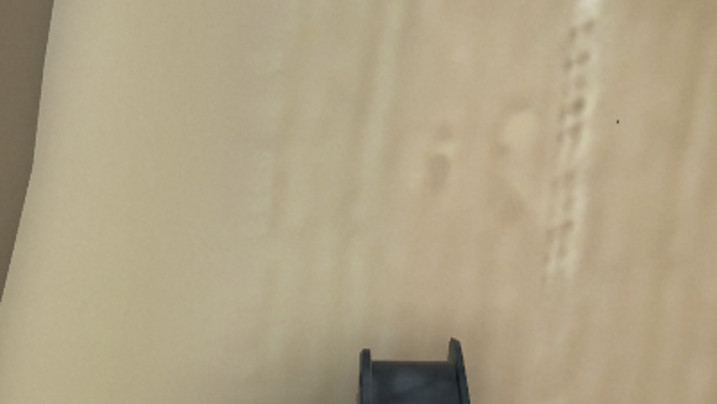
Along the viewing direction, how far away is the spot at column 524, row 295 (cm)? 18.4
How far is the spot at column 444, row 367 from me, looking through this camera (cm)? 16.9
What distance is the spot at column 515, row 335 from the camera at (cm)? 18.4
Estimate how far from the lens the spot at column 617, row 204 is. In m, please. 0.183
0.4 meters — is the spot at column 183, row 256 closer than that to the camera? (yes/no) Yes
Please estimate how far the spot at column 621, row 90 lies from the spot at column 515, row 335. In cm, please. 5.8
